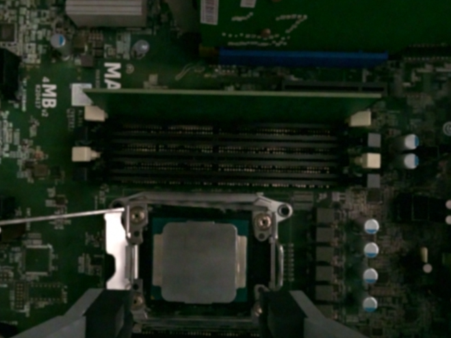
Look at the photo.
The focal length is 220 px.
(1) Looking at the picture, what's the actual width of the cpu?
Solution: approximately 5 centimeters
